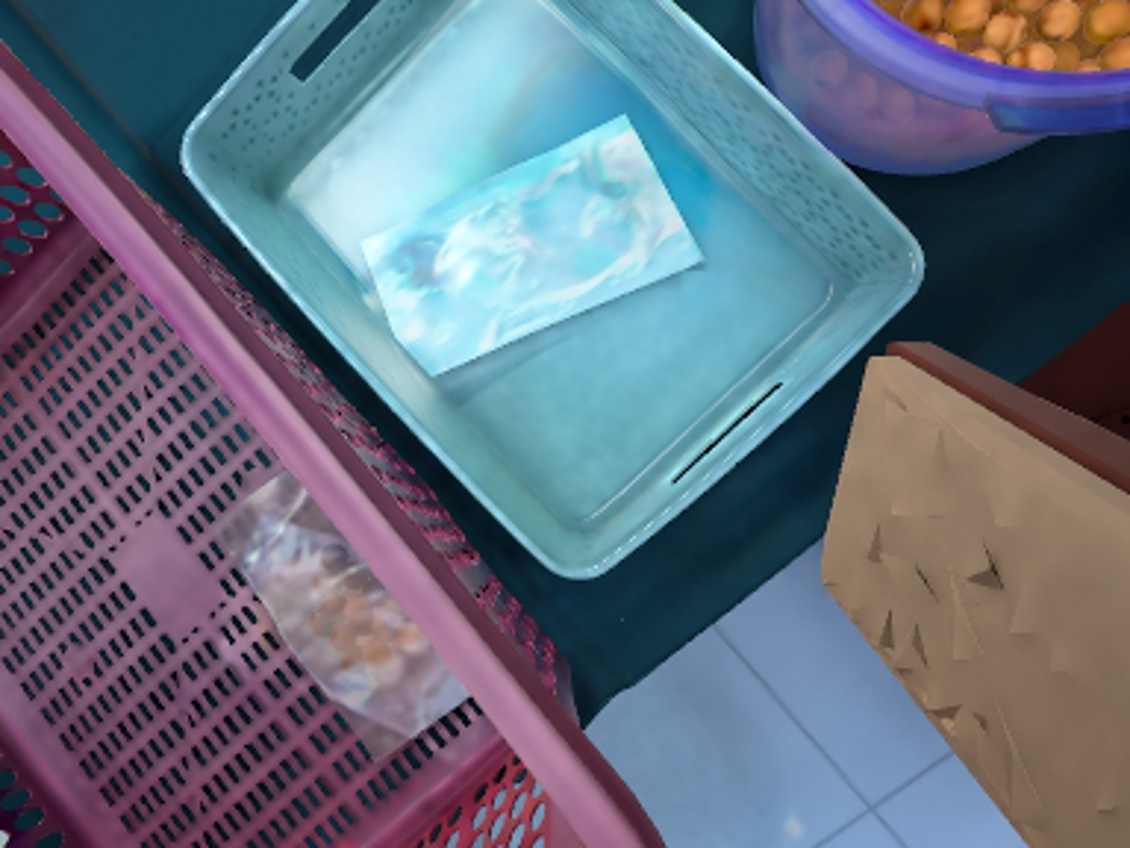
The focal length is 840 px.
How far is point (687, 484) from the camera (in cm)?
39.8
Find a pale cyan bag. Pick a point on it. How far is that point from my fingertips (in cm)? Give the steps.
Where the fingertips would meet: at (413, 470), depth ≈ 7.4 cm
Pale cyan bag: at (575, 213), depth ≈ 47.9 cm
Forward = object depth − fingertip depth = 47.9 − 7.4 = 40.5 cm
Right of the fingertips ≈ 7.9 cm
Down from the fingertips ≈ -12.4 cm
Total distance = √(forward² + right² + down²) = √(40.5² + 7.9² + (-12.4)²) = 43.1 cm
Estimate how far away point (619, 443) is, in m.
0.48
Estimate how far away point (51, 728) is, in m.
0.57
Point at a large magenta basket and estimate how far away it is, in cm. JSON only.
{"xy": [251, 375], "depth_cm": 23.1}
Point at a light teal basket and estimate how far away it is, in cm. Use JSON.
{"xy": [428, 125], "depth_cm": 50.3}
